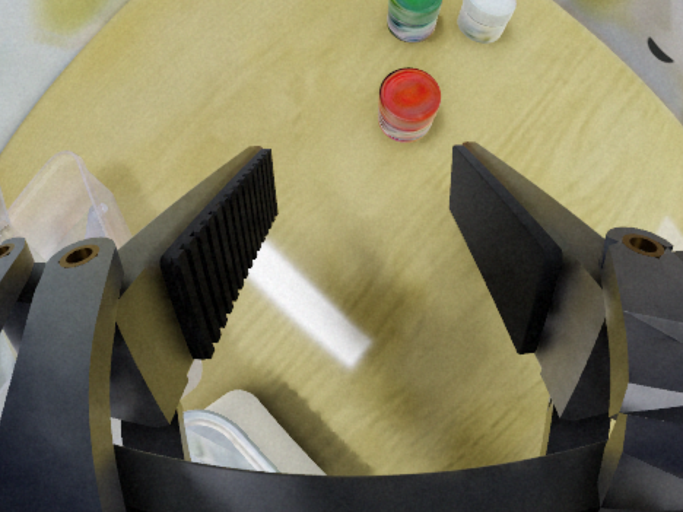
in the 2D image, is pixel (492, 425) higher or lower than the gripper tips lower
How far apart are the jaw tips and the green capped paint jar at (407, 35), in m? 0.158
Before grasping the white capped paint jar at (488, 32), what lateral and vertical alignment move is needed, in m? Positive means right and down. (0.082, -0.054)
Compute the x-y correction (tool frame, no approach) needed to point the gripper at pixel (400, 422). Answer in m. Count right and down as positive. (0.019, 0.153)
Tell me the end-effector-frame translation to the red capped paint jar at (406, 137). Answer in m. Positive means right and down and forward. (0.024, 0.012, 0.106)
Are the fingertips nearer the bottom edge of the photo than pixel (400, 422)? no
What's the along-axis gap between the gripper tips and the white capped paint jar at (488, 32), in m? 0.145
